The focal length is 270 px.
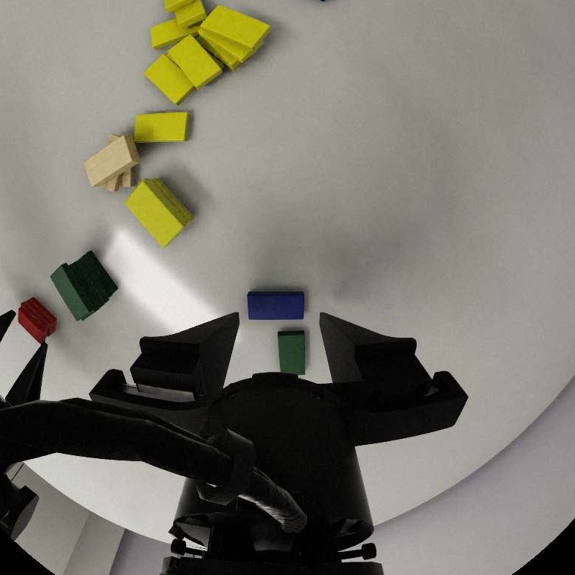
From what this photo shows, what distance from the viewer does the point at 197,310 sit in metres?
0.21

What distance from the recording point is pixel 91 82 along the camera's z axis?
13.5 cm

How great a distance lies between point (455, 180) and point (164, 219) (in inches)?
8.57

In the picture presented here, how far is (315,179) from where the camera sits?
0.573 ft

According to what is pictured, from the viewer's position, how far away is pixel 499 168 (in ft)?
0.55

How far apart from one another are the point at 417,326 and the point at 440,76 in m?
0.21

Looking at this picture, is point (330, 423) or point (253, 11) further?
point (253, 11)

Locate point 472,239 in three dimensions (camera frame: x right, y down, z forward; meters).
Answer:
(0.160, -0.037, 0.192)

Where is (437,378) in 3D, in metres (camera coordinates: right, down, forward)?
(0.070, 0.045, 0.111)

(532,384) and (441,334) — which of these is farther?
(532,384)

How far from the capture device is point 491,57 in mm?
127

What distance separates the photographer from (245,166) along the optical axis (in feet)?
0.56

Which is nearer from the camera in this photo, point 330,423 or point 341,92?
point 330,423

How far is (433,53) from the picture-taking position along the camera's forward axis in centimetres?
13.3

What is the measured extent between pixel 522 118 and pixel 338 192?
0.684 ft

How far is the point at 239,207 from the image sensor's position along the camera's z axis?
7.13 inches

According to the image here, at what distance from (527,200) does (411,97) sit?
0.507ft
